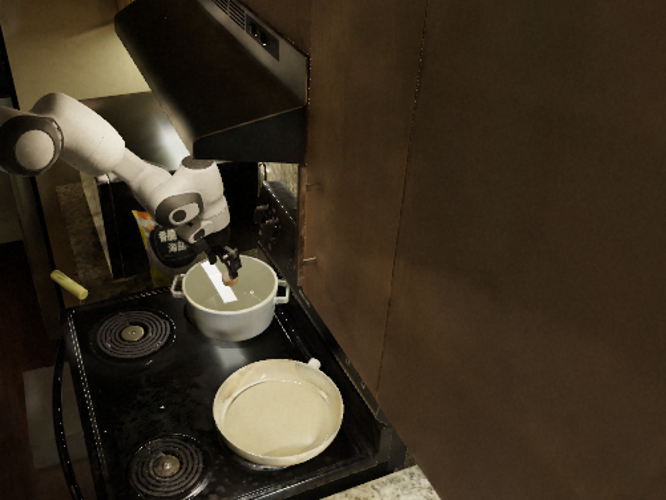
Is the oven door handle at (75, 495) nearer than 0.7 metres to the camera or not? No
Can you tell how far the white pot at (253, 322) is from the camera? 1.69 metres
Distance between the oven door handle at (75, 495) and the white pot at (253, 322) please 0.56 metres
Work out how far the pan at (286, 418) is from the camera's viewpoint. 1.52 metres
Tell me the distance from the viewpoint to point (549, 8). 0.47 metres
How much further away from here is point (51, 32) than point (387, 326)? 1.35 metres
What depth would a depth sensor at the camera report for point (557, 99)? 0.48 metres
